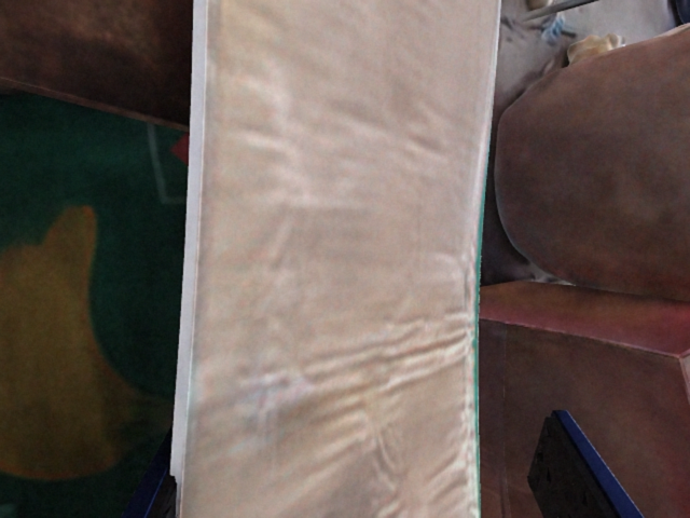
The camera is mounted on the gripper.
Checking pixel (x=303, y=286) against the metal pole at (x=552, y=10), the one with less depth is pixel (x=303, y=286).
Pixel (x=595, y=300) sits 40.9 centimeters from the camera.
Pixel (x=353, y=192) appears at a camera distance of 11.8 centimeters.
